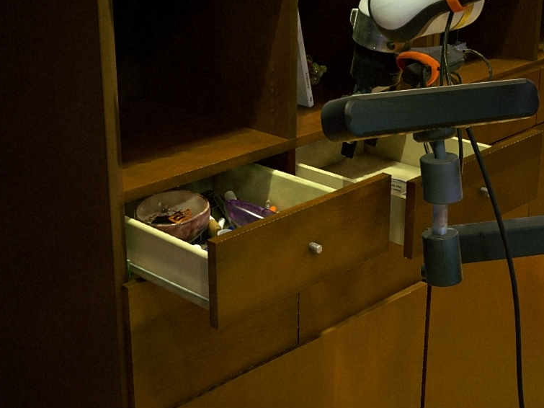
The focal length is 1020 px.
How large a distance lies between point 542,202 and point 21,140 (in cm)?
121.6

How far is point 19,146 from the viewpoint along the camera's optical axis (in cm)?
150.1

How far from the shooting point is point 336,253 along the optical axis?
56.42 inches

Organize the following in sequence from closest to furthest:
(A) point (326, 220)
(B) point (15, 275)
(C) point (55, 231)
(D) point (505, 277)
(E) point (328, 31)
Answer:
(A) point (326, 220) < (C) point (55, 231) < (B) point (15, 275) < (E) point (328, 31) < (D) point (505, 277)

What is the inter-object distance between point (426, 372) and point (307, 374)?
1.303 ft

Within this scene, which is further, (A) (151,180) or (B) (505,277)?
(B) (505,277)

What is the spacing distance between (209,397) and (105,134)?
0.48 meters

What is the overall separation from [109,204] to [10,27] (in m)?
0.30

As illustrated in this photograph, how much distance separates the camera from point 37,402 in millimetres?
1672

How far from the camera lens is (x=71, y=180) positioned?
1426 millimetres

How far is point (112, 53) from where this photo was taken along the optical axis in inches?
51.74

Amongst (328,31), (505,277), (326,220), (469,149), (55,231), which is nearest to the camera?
(326,220)

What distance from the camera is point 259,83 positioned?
1.62m

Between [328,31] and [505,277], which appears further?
[505,277]

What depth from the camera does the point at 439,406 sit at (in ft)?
7.00

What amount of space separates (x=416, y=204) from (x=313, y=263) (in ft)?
0.61

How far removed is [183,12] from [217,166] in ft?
1.10

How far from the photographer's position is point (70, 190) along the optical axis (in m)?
1.43

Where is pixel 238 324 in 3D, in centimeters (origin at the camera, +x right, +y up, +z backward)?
(-5.3, -19.0, -160.3)

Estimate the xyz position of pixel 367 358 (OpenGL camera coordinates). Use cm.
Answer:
(17.6, -28.4, -187.4)

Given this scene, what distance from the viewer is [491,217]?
163.7 centimetres

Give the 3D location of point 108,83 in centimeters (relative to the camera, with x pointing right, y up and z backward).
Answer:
(-21.2, 15.5, -132.1)

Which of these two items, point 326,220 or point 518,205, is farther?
point 518,205
